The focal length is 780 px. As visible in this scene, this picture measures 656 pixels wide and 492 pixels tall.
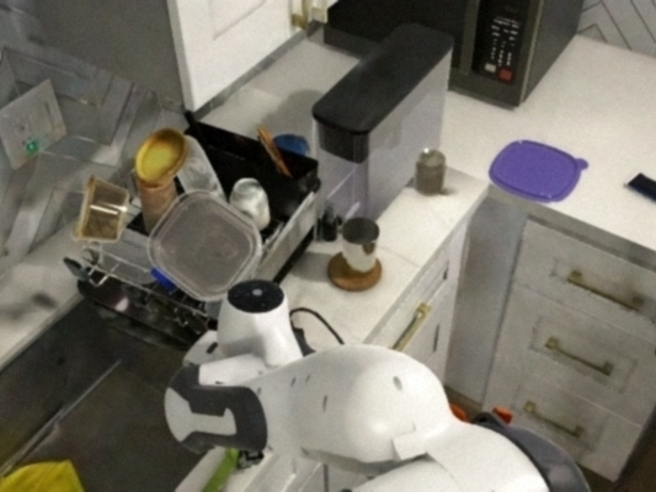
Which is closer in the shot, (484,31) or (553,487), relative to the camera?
(553,487)

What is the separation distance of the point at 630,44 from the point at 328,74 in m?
0.74

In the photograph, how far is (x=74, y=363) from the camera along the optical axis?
1.47m

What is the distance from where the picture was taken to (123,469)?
56.17 inches

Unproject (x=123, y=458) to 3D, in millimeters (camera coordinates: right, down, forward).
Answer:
(-381, 396, 1442)

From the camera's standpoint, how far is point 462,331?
1991mm

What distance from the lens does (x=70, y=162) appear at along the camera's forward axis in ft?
4.80

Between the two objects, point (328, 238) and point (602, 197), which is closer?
point (328, 238)

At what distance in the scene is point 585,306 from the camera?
1671mm

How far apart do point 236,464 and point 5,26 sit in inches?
30.39

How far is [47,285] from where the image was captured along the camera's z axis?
1.42 metres

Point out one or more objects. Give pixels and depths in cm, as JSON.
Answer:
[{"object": "food tub", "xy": [192, 257], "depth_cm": 120.7}, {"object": "water dispenser", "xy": [348, 106], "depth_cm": 135.3}, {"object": "drawer", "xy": [564, 331], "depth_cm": 176.6}]

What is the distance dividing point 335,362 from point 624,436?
145.2 centimetres

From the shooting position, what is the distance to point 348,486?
167.9 cm

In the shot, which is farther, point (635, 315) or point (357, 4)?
point (357, 4)

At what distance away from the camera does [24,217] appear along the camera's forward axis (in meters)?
1.42

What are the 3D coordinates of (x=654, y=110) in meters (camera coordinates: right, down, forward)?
(0.733, -0.306, 1.763)

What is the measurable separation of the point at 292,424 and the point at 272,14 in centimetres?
76.4
